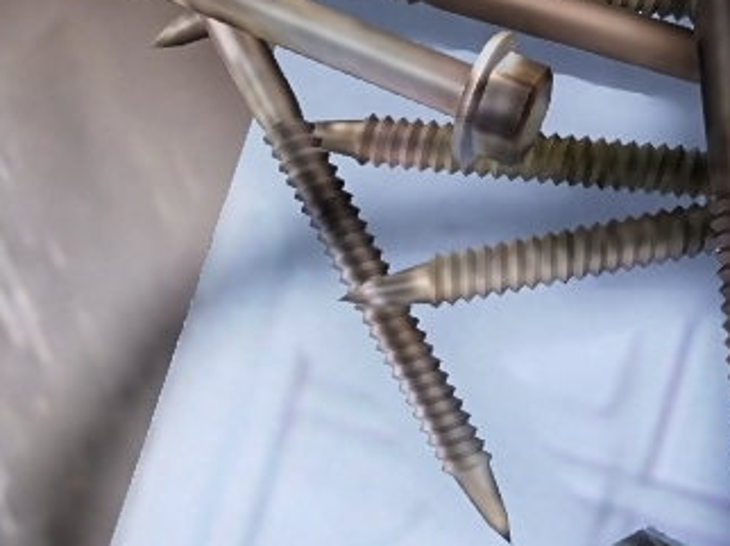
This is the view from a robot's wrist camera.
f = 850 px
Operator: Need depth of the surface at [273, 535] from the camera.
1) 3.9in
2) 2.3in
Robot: 1
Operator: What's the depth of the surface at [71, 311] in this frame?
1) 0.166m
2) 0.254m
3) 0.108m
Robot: 3
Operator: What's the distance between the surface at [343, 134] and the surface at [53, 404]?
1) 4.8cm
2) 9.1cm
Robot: 1
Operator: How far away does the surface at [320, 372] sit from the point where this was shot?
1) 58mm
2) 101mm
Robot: 2
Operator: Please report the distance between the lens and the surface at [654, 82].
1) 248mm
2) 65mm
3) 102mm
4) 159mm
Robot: 3
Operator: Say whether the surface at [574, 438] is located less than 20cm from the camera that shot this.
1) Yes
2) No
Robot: 1
